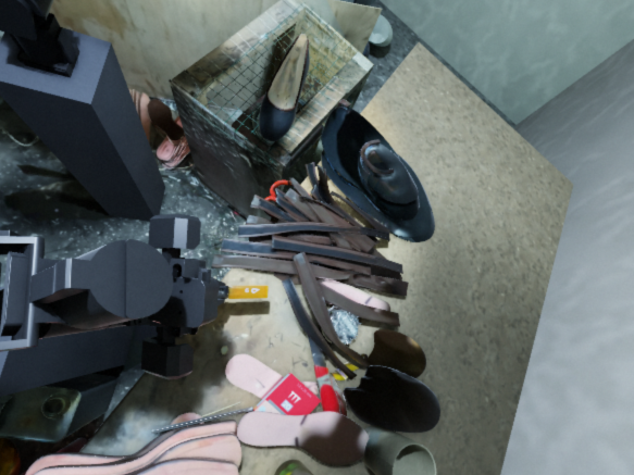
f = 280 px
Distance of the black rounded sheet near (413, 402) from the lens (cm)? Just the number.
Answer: 45.7
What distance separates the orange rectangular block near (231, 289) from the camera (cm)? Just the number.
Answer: 40.1
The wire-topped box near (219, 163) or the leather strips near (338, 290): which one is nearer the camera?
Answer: leather strips
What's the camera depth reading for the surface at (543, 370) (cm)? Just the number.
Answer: 62.8
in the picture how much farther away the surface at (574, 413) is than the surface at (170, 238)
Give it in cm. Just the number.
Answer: 20.7
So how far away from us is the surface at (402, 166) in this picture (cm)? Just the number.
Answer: 57.2
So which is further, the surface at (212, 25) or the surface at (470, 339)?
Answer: surface at (212, 25)
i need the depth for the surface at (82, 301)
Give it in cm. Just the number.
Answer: 17.6
